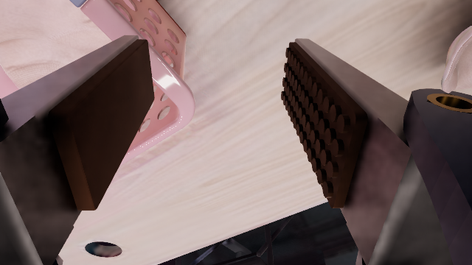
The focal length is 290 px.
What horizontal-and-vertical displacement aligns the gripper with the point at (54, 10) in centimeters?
10.1 centimeters left, then 0.7 centimeters up

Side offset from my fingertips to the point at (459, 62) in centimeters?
15.8 centimeters right

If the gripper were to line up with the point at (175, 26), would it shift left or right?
left

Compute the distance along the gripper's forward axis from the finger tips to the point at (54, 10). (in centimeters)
about 10.1 centimeters

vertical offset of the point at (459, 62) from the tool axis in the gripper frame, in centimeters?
2.5 centimeters down

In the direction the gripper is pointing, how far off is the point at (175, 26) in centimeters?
about 10.3 centimeters

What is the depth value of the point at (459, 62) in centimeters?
about 19.2 centimeters

